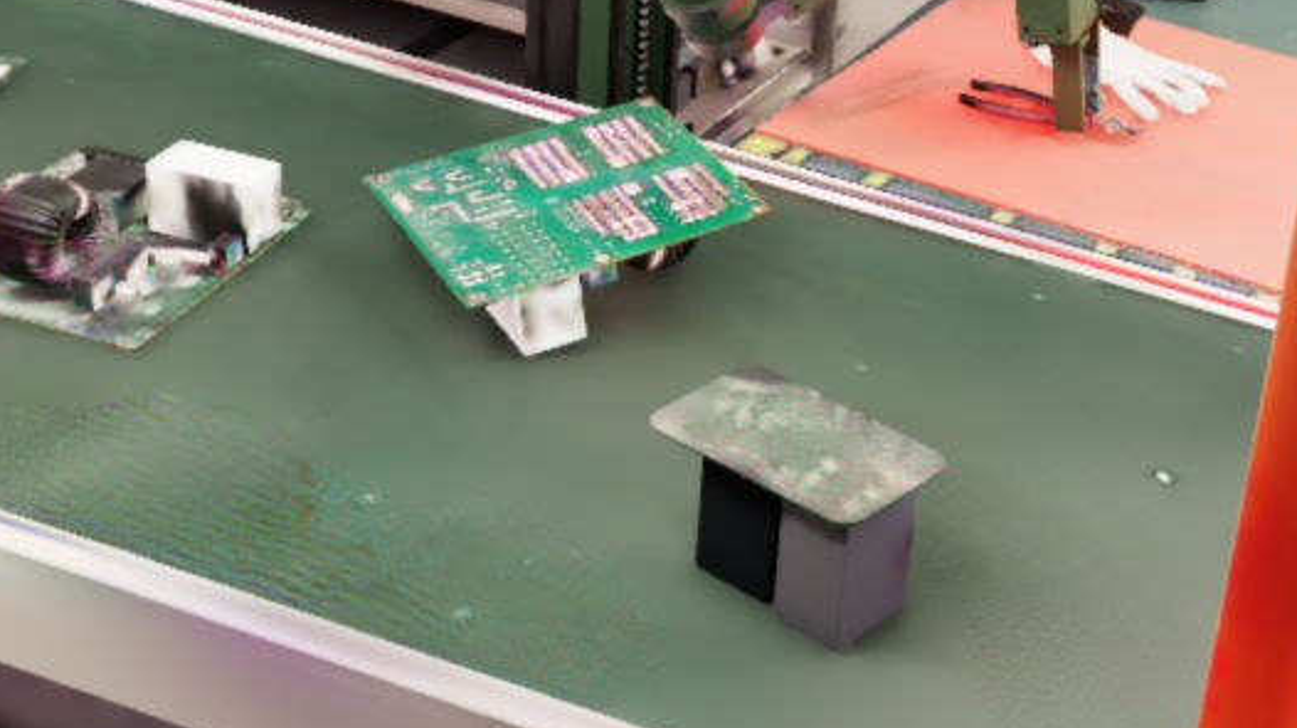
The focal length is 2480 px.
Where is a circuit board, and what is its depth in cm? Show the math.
Position in the image: (193, 218)
Edges: (41, 172), (155, 335)
Size in pixels = √((155 − 41)² + (335 − 172)²) = 199 px
Actual size ≈ 13.0 cm
Depth = focal length × actual size ÷ size in pixels = 2480 × 13.0 ÷ 199 = 162.0 cm
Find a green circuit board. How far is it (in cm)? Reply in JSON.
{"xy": [627, 164], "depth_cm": 168.0}
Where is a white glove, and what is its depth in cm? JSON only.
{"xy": [1150, 70], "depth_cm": 208.1}
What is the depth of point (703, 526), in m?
1.383
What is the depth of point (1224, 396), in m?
1.642
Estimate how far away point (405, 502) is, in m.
1.425
